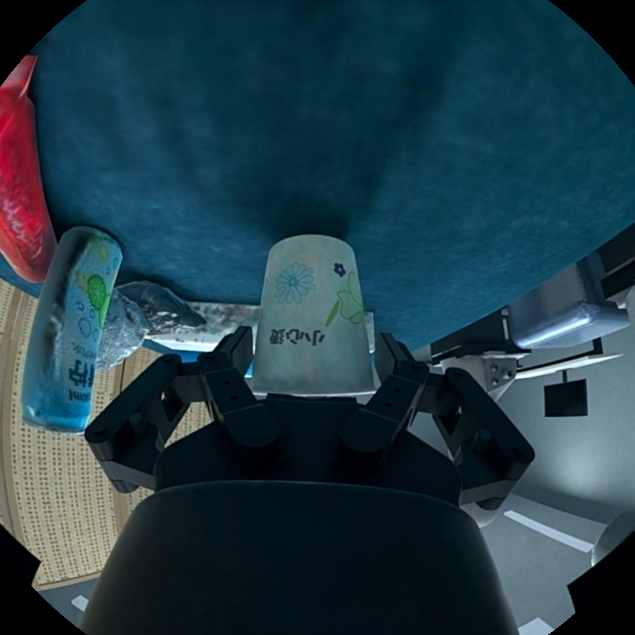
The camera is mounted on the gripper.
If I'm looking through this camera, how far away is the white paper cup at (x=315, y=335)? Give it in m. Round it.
Approximately 0.12 m.
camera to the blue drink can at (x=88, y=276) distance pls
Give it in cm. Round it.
Approximately 14 cm.
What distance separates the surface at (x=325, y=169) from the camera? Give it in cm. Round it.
Approximately 11 cm.
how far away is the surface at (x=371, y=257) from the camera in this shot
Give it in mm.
Approximately 194 mm.
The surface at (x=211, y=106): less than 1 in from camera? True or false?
False.
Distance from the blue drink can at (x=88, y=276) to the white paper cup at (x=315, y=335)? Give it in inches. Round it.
Approximately 6 in.
